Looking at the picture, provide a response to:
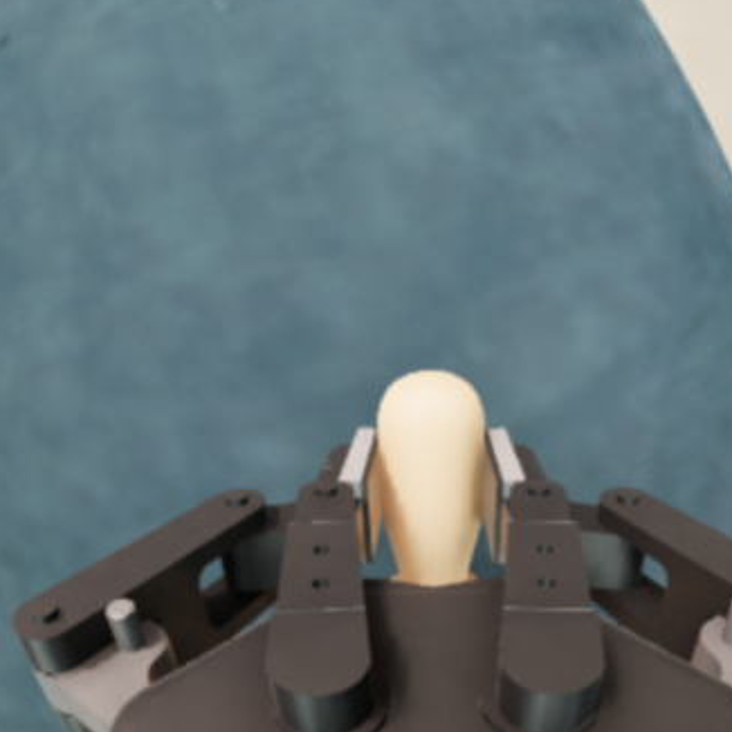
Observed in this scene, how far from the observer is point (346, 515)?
10.4cm

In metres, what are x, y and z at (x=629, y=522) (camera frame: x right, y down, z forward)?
(0.049, 0.030, 0.092)

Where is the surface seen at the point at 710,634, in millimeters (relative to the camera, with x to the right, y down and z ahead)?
(53, 44, 68)

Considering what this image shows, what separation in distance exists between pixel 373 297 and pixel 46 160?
14.6cm

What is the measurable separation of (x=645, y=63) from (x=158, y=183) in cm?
20.0

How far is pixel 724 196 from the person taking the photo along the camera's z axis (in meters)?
0.18

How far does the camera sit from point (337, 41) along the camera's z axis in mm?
182

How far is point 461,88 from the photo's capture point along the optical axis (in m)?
0.18

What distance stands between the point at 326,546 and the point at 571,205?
0.520ft

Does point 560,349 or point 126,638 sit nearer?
point 126,638

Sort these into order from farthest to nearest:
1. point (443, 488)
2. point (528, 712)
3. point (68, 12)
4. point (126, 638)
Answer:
point (68, 12) → point (443, 488) → point (126, 638) → point (528, 712)

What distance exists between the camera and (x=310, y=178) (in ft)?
0.61

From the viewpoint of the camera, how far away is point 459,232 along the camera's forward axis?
7.42 inches

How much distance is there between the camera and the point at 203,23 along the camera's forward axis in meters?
0.18

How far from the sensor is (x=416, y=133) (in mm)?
185

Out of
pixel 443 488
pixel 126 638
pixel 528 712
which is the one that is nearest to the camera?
pixel 528 712

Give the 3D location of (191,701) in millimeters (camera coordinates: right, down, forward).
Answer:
(-23, 42, 58)

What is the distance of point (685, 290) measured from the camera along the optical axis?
189 millimetres

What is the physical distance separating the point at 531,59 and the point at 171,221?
5.86 inches

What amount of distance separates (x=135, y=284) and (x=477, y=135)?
13.7cm

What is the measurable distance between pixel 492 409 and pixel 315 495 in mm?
100

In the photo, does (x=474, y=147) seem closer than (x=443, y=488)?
No
